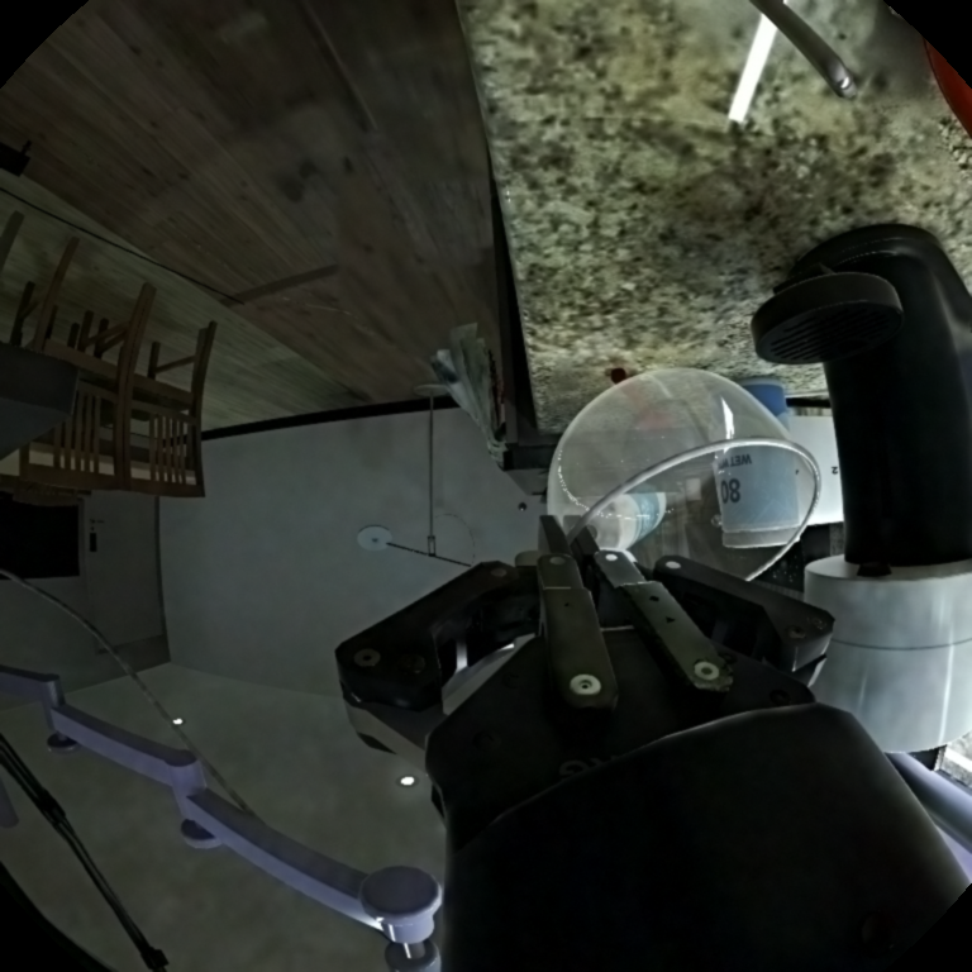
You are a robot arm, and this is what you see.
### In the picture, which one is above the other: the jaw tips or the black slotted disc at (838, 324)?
the black slotted disc at (838, 324)

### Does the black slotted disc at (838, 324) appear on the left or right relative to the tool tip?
right

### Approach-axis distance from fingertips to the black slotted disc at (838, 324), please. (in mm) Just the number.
6

